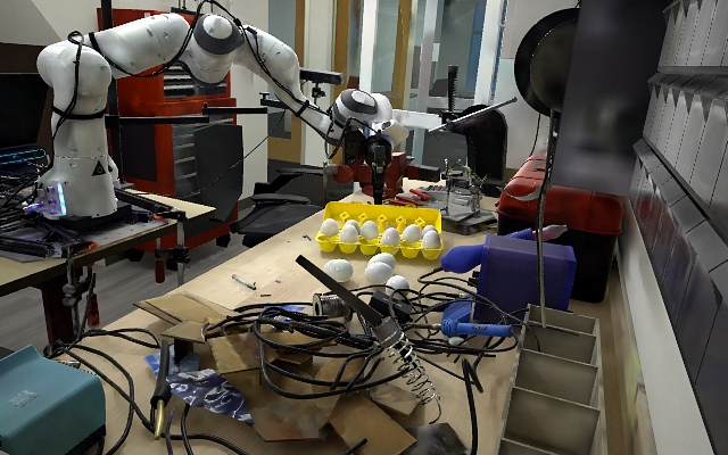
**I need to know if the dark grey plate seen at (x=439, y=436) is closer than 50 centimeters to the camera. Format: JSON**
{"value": false}

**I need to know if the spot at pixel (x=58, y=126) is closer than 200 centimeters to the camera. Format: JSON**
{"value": true}

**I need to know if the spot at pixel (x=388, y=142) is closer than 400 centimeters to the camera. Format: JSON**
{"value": true}

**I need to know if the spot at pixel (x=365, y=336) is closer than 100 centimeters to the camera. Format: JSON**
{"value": true}

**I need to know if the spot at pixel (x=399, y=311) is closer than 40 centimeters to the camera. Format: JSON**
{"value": false}

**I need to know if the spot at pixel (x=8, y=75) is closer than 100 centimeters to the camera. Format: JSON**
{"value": false}

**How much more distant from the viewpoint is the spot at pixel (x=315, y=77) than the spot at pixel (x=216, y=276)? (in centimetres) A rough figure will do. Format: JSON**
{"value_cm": 55}

